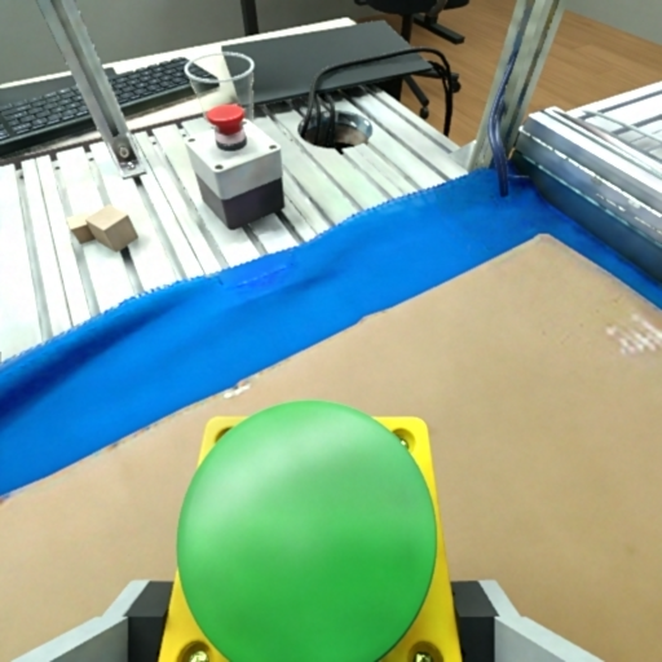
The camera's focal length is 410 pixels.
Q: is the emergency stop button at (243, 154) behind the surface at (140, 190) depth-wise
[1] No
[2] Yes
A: 1
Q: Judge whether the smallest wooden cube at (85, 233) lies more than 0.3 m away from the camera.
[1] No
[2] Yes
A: 2
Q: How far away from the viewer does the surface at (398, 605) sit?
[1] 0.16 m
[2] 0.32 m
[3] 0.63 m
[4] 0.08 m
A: 4
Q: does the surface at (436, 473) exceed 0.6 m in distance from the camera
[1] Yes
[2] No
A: 2
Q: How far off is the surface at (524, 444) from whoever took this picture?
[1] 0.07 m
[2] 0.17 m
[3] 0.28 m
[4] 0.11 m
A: 3
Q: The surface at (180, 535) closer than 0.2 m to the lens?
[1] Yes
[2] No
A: 1
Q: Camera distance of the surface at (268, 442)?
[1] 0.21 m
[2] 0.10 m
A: 2
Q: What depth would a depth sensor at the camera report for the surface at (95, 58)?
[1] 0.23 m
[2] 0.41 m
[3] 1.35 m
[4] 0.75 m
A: 2
